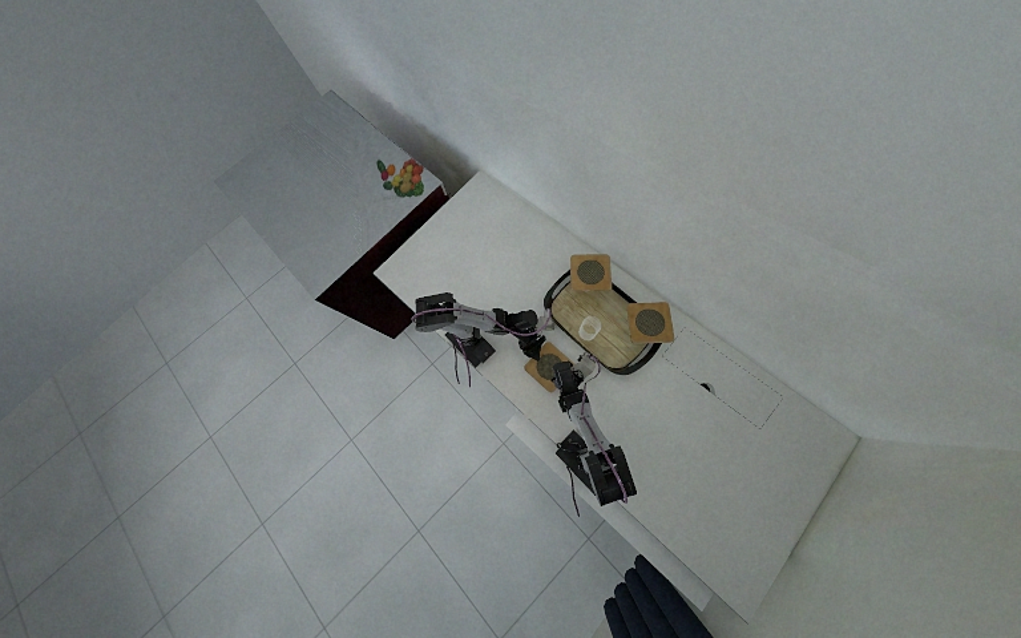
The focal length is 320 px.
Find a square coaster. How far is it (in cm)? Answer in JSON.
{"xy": [600, 270], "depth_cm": 121.6}
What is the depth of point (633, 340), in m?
1.132
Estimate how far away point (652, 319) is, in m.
1.148
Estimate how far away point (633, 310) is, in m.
1.163
